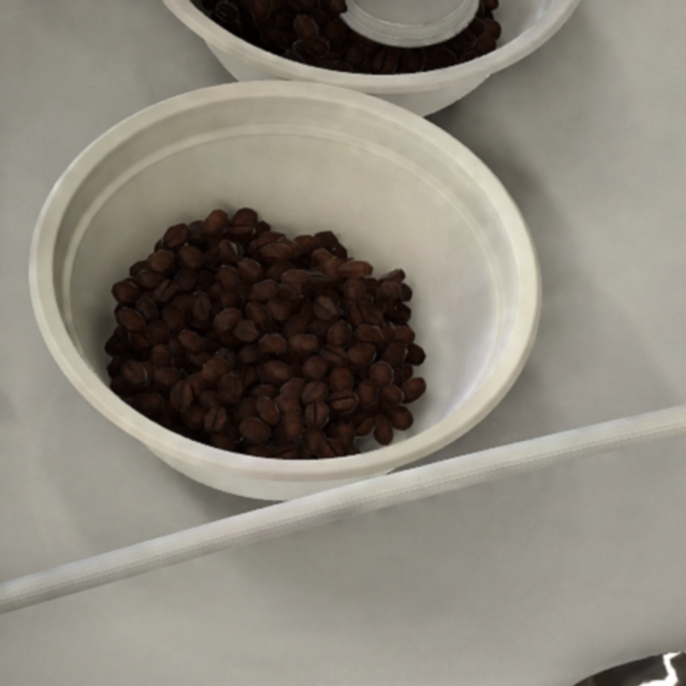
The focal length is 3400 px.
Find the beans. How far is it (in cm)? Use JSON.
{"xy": [368, 418], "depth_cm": 106.2}
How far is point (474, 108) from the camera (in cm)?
116.0
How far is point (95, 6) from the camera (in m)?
1.171
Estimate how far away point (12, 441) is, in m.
1.057
